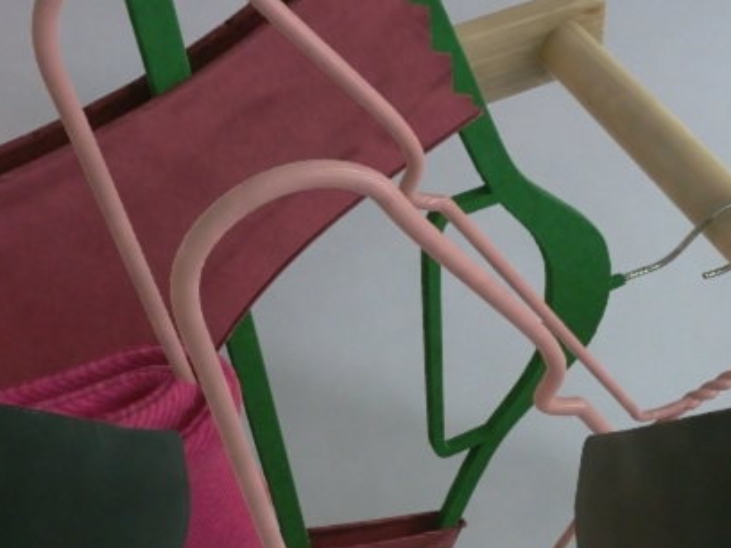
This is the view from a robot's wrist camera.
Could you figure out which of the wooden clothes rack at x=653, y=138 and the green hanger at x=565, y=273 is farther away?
My answer is the wooden clothes rack.
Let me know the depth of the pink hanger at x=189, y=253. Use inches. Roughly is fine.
Estimated at 4 in.
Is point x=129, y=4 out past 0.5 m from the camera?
no
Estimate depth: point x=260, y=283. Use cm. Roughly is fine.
Maybe 27 cm.
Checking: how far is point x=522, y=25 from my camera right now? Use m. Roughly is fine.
That's 0.44 m.
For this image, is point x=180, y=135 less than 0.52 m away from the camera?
yes
